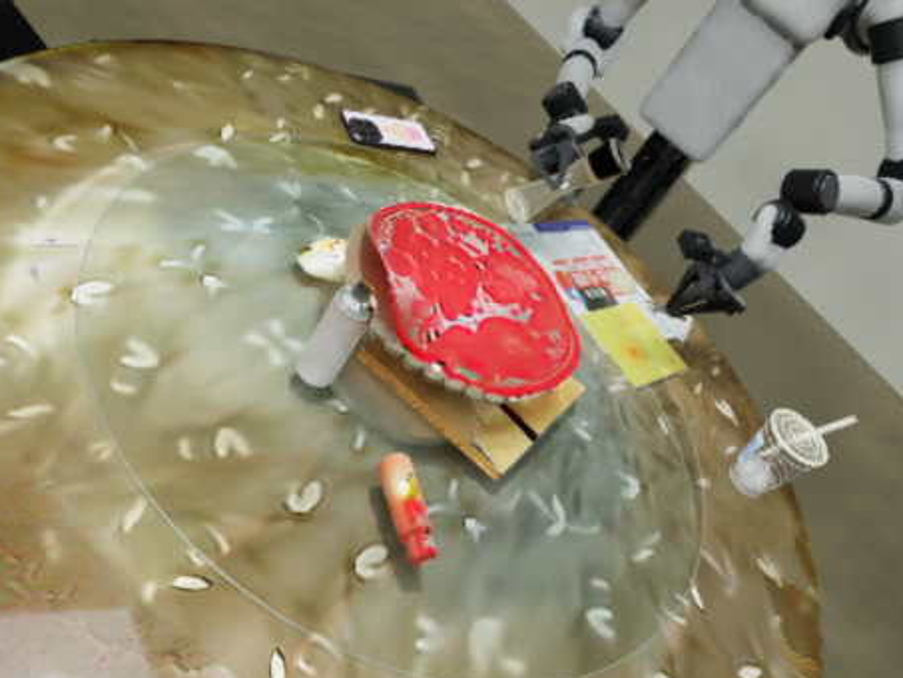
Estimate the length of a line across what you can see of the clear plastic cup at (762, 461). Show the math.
Actual size ~ 7.3 cm
Opposite edges: (747, 446), (785, 483)
Size in pixels = sqrt((785 - 747)**2 + (483 - 446)**2) = 53 px
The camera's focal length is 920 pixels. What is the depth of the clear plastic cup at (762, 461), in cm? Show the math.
Distance from the camera = focal length * actual size / size in pixels = 920 * 7.3 / 53 = 126.7 cm
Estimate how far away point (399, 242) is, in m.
1.17
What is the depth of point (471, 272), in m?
1.21
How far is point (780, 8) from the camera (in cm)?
155.3
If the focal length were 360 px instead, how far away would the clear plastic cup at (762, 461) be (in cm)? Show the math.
Distance from the camera = focal length * actual size / size in pixels = 360 * 7.3 / 53 = 49.6 cm
